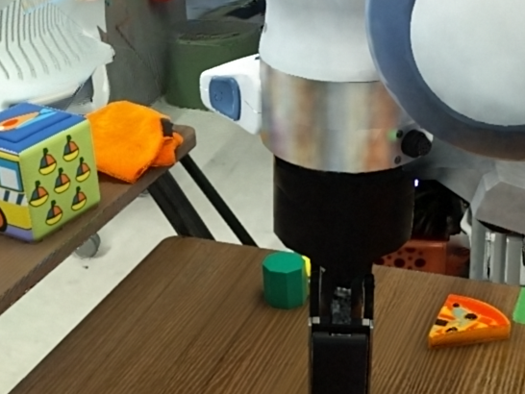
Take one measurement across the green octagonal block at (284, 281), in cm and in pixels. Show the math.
True size ≈ 5.4 cm
Edge pixels: (283, 251), (286, 309)
Size in the image = √((286 − 283)² + (309 − 251)²) = 58 px
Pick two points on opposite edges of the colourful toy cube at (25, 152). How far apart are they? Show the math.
True size ≈ 11.4 cm
Edge pixels: (16, 104), (43, 238)
Size in the image = √((43 − 16)² + (238 − 104)²) = 137 px
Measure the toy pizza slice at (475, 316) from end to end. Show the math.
True size ≈ 6.0 cm
Edge pixels: (434, 323), (502, 313)
Size in the image = √((502 − 434)² + (323 − 313)²) = 69 px
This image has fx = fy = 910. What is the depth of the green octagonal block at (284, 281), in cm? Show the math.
Distance from the camera = focal length × true size ÷ size in the image = 910 × 5.4 ÷ 58 = 84.7 cm
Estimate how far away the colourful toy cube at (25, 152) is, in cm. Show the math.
Distance from the camera = focal length × true size ÷ size in the image = 910 × 11.4 ÷ 137 = 75.7 cm
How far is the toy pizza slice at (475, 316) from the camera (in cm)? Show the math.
Distance from the camera = focal length × true size ÷ size in the image = 910 × 6.0 ÷ 69 = 79.1 cm
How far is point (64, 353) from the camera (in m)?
0.80
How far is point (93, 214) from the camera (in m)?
0.75
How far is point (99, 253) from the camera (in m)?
2.44
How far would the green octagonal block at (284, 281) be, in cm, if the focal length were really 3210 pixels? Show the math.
Distance from the camera = focal length × true size ÷ size in the image = 3210 × 5.4 ÷ 58 = 298.9 cm
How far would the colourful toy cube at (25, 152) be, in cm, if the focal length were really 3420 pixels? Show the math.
Distance from the camera = focal length × true size ÷ size in the image = 3420 × 11.4 ÷ 137 = 284.6 cm
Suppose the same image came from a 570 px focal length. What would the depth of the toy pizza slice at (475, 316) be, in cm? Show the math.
Distance from the camera = focal length × true size ÷ size in the image = 570 × 6.0 ÷ 69 = 49.6 cm
